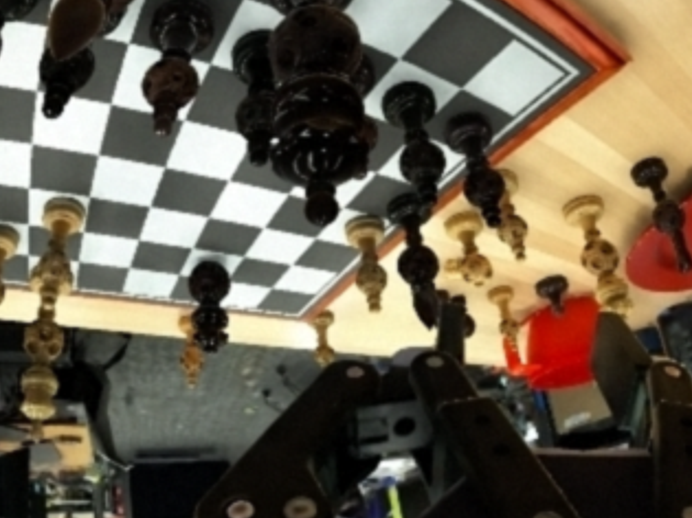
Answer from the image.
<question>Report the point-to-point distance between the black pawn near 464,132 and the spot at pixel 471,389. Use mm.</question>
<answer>194 mm.</answer>
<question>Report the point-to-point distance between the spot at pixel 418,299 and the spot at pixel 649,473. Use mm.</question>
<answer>226 mm.</answer>
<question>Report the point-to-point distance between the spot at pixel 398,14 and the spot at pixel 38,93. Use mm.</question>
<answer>173 mm.</answer>
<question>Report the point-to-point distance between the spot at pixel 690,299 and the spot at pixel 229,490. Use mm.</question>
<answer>731 mm.</answer>
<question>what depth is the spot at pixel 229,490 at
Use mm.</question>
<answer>80 mm.</answer>
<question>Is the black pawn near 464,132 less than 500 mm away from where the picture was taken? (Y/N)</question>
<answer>Y.</answer>
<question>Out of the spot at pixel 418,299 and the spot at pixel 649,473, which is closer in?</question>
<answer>The spot at pixel 649,473.</answer>
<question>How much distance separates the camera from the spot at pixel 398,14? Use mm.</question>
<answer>214 mm.</answer>
